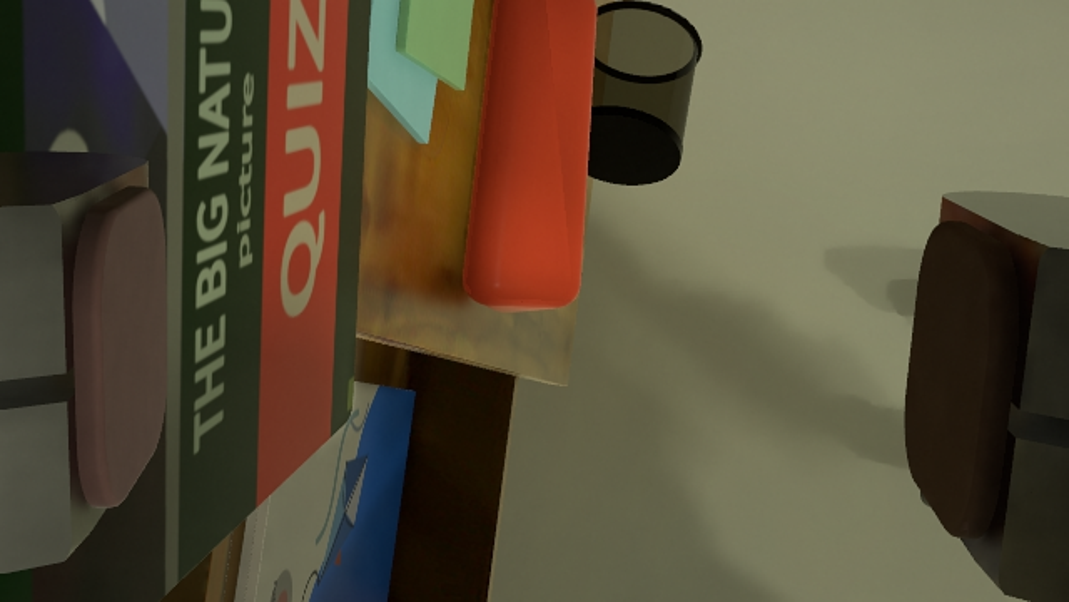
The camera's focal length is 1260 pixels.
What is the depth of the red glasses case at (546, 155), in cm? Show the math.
Physical size: about 5.6 cm
Edges: (477, 152), (587, 158)
Size in pixels = sqrt((587 - 477)^2 + (158 - 152)^2) = 110 px
Depth = focal length * physical size / size in pixels = 1260 * 5.6 / 110 = 64.1 cm
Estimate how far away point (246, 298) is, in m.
0.305
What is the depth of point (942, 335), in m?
0.132
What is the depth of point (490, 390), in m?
0.976
